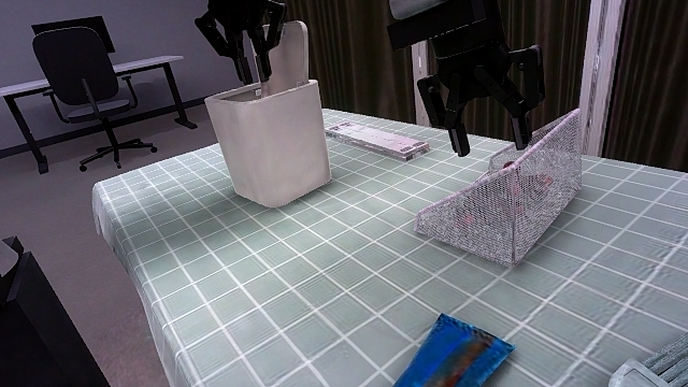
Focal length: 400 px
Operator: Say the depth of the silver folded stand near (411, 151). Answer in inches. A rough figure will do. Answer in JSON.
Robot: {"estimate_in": 27}
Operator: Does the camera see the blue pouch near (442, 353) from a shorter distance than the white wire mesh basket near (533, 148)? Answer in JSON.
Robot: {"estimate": true}
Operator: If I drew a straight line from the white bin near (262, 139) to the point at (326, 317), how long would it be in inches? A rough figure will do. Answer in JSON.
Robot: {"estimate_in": 11}
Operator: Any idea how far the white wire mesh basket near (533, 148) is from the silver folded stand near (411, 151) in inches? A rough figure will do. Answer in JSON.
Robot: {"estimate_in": 13}
